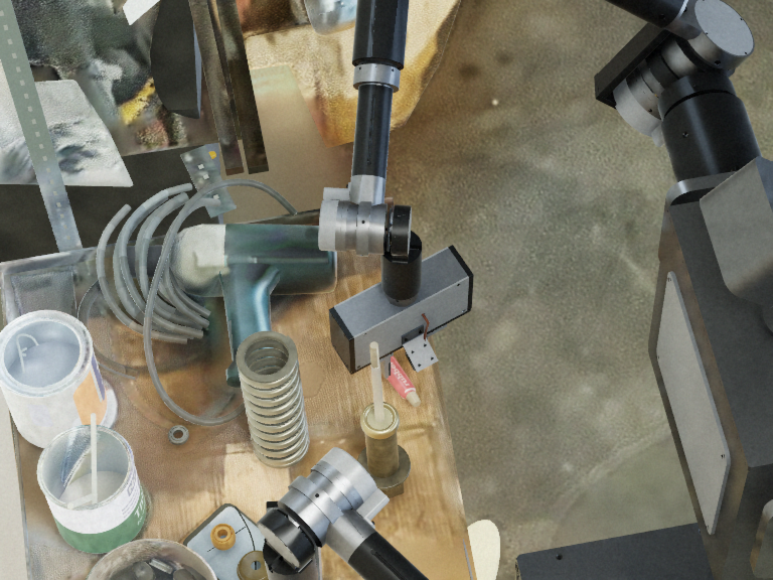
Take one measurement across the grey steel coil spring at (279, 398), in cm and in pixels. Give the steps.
True span ≈ 6.4 cm
Edge pixels: (244, 404), (302, 395)
Span in pixels = √((302 - 244)² + (404 - 395)²) = 59 px
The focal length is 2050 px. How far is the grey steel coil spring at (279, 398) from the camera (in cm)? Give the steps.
Distance from the camera = focal length · true span / span in pixels = 2050 · 6.4 / 59 = 222.4 cm
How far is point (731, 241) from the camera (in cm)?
180.6
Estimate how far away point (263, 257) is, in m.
2.364
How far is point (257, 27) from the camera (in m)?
3.741
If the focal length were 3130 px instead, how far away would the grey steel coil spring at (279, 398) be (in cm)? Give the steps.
Distance from the camera = focal length · true span / span in pixels = 3130 · 6.4 / 59 = 339.5 cm
